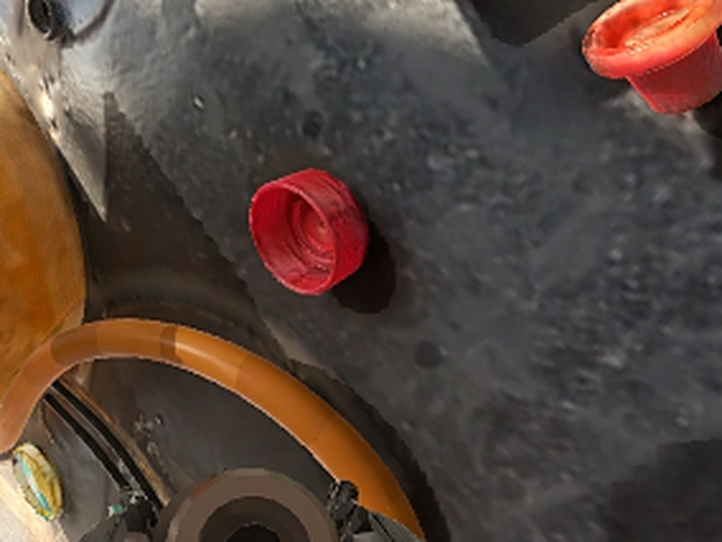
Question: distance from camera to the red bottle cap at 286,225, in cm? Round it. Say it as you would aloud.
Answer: thirty-eight centimetres

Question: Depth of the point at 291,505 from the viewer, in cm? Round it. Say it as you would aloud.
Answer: eight centimetres

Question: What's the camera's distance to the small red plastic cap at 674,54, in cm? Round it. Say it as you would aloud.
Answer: twenty-three centimetres

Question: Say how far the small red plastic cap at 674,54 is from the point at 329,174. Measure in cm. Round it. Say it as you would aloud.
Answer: fifteen centimetres

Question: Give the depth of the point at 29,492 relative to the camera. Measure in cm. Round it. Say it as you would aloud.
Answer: sixty-six centimetres

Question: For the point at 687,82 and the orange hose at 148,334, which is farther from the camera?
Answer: the orange hose at 148,334

